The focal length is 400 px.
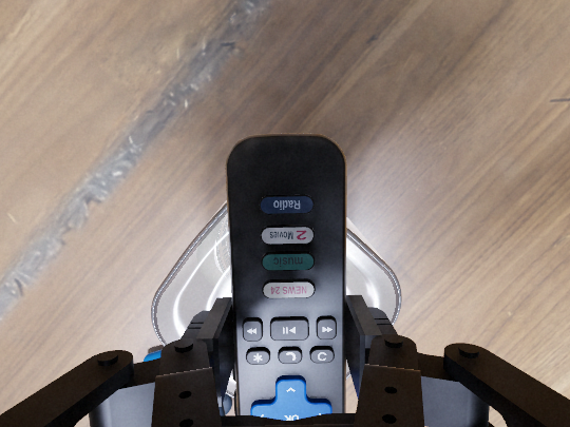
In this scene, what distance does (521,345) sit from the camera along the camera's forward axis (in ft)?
0.98

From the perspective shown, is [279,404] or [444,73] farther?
[444,73]

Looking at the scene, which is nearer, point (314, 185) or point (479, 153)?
point (314, 185)

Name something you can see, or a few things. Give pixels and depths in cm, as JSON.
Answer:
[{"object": "black tv remote", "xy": [288, 274], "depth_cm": 13.6}]

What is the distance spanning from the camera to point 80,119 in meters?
0.27

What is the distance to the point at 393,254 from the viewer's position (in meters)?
0.29

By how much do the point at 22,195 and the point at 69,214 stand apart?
1.29 inches

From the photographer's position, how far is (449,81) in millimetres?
268

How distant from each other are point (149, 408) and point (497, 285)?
269 millimetres

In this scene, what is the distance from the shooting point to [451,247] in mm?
287

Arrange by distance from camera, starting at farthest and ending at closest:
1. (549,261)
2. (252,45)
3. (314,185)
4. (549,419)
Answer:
(549,261), (252,45), (314,185), (549,419)

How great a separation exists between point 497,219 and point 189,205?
21.9cm

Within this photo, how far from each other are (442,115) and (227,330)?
215 millimetres

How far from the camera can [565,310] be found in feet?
0.97

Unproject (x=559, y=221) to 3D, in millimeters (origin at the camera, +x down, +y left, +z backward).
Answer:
(6, -198, -284)

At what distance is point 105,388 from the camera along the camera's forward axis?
94 millimetres

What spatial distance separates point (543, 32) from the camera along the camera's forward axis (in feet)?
0.86

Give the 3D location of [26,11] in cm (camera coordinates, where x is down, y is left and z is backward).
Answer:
(-12.8, 16.2, -26.0)
